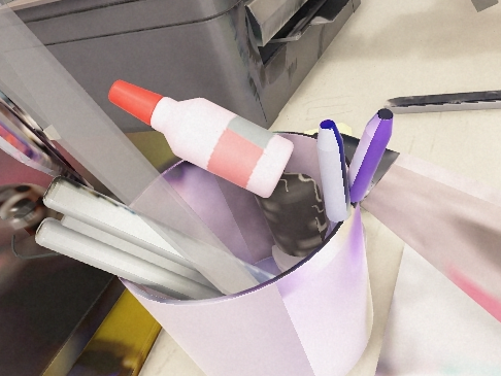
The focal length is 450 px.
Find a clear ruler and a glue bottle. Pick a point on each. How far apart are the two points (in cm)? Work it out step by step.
Clear ruler: at (44, 100), depth ≈ 10.6 cm
Glue bottle: at (228, 137), depth ≈ 21.8 cm
Difference in the image plane ≈ 3.0 cm
Depth difference = 21.8 - 10.6 = 11.2 cm
Distance = √(difference in the image plane² + depth difference²) = √(3.0² + 11.2²) = 11.6 cm
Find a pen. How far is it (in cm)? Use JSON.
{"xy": [376, 135], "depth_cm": 14.5}
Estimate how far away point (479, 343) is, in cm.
22.2
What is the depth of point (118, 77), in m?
0.455
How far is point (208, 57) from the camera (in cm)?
39.3
